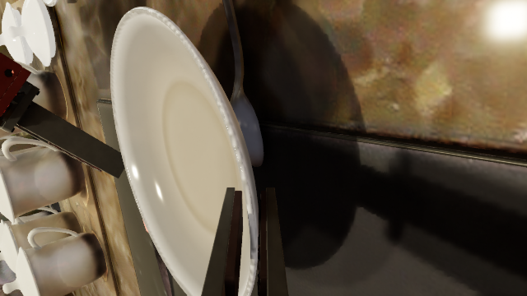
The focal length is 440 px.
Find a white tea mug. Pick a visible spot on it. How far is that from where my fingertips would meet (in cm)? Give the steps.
Where the fingertips would meet: pixel (250, 209), depth: about 18.7 cm
White tea mug: pixel (37, 172), depth: about 58.9 cm
Forward = object depth - fingertip depth = 58.9 - 18.7 = 40.2 cm
Right of the fingertips: about -29.6 cm
Down from the fingertips: about 0.6 cm
Straight-line distance = sqrt(forward^2 + right^2 + down^2) = sqrt(40.2^2 + (-29.6)^2 + 0.6^2) = 49.9 cm
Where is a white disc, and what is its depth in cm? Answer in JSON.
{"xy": [39, 20], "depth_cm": 54.6}
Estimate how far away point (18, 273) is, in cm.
61.2
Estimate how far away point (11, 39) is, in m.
0.602
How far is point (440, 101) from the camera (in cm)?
16.7
